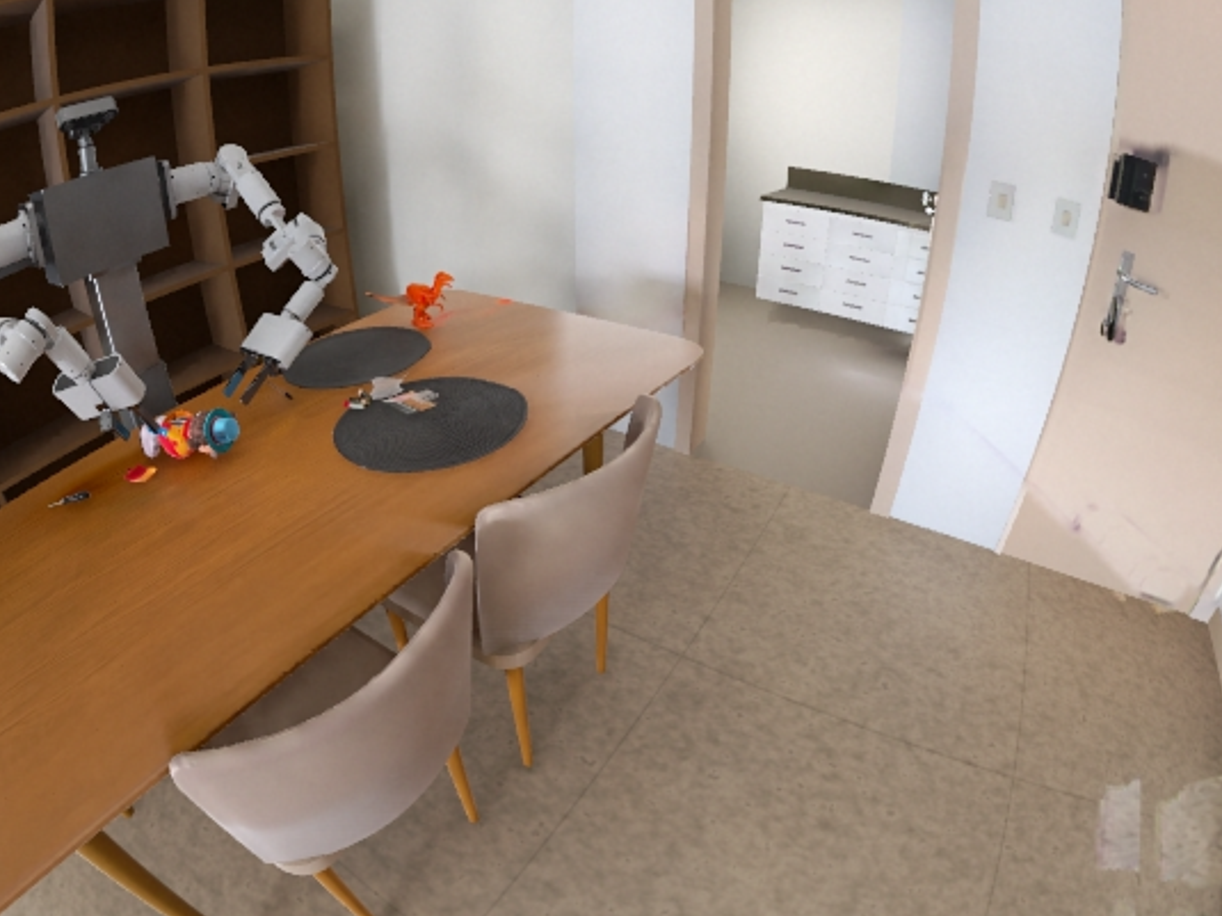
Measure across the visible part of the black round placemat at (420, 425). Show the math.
Real size ≈ 39.0 cm
Edges: (333, 440), (527, 408)
Apparent size = √((527 - 333)² + (440 - 408)²) = 197 px
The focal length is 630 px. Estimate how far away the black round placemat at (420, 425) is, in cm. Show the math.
Depth = focal length × real size / apparent size = 630 × 39.0 / 197 = 124.7 cm
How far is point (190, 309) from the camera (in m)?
2.362
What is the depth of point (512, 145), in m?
2.388
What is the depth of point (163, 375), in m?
1.358
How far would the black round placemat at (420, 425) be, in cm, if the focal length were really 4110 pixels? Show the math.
Depth = focal length × real size / apparent size = 4110 × 39.0 / 197 = 813.7 cm
